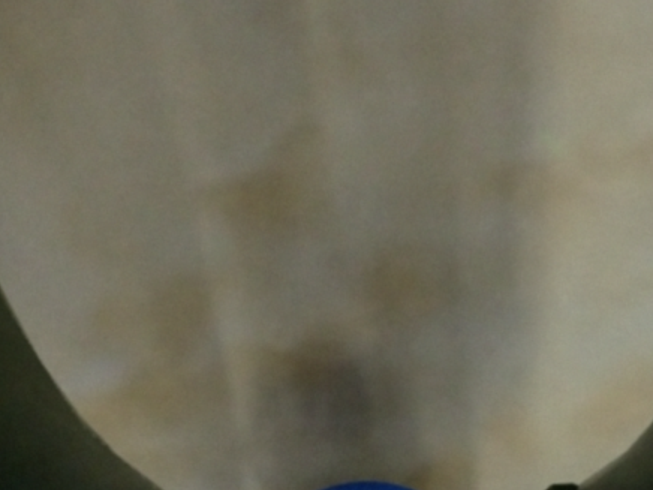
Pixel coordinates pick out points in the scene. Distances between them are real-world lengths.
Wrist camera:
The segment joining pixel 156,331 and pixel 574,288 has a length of 66 millimetres.
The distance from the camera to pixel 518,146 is 107 millimetres.
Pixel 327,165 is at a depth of 110 millimetres.
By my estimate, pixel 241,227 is 113 millimetres from the camera.
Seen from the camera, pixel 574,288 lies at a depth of 112 millimetres.
